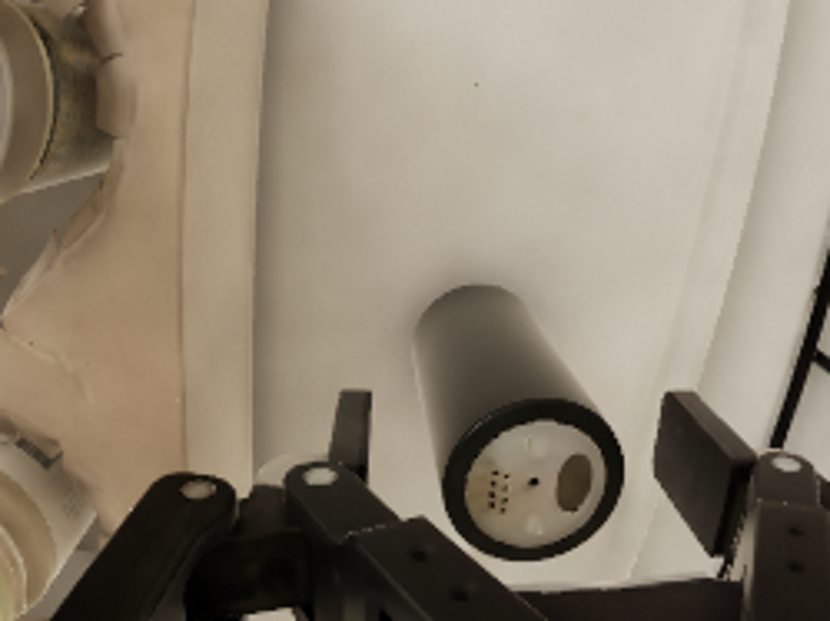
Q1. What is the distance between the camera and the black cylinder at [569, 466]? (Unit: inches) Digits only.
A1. 5.6

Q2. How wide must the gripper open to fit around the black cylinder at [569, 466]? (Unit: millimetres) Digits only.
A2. 37

